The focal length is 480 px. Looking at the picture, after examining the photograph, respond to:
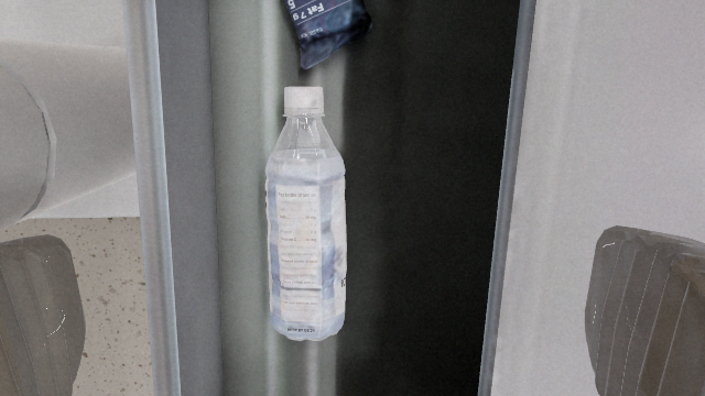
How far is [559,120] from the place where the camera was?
176mm

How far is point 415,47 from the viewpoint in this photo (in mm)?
390

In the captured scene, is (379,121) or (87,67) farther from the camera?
(87,67)

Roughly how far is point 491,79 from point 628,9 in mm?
234

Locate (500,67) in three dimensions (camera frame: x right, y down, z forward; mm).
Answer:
(123, -109, 396)

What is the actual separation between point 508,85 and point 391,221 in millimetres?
153

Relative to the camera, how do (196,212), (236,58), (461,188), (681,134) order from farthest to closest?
(461,188) → (236,58) → (196,212) → (681,134)

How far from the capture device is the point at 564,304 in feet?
0.64

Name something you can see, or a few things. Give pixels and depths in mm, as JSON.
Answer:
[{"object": "plastic bottle", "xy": [300, 171], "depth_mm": 346}]

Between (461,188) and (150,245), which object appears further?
(461,188)

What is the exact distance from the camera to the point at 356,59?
391mm

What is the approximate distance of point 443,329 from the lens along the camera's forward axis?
45.2 cm

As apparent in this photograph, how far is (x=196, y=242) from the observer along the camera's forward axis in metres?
0.36

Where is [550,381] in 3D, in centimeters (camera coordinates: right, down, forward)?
(8.4, 7.8, 20.2)

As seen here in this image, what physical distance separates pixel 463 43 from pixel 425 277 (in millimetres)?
208

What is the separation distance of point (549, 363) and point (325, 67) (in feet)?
0.92

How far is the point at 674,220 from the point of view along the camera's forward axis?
0.614ft

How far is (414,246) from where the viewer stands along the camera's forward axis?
0.43 metres
